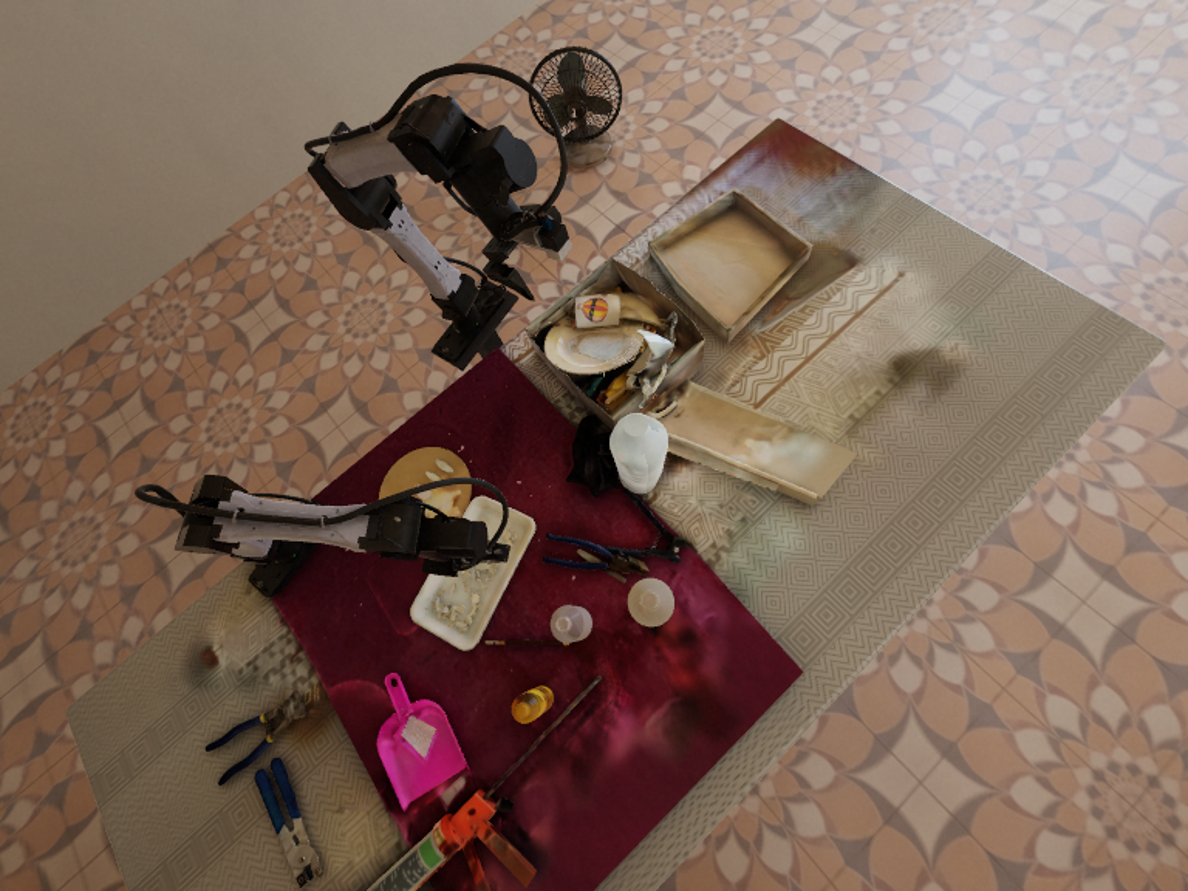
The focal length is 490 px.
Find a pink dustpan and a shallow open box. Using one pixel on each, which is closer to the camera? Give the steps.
Pink dustpan: pixel (404, 781), depth ≈ 86.7 cm
Shallow open box: pixel (710, 271), depth ≈ 112.7 cm
Comparison: 86.7 < 112.7
Closer: pink dustpan
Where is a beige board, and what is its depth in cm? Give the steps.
Position in the image: (781, 458)
Edge pixels: (657, 406), (833, 483)
Size in the image = √((833 - 657)² + (483 - 406)²) = 192 px
Physical size ≈ 34.8 cm
Depth = focal length · physical size / size in the image = 490 · 34.8 / 192 = 88.8 cm
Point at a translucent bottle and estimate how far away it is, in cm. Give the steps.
Position in the image: (638, 611)
Edge pixels: (651, 578), (651, 626)
Size in the image = 626 - 578 = 48 px
Physical size ≈ 7.1 cm
Depth = focal length · physical size / size in the image = 490 · 7.1 / 48 = 72.5 cm
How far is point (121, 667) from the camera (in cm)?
101.3
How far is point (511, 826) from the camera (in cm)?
82.6
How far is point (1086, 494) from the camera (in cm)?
160.1
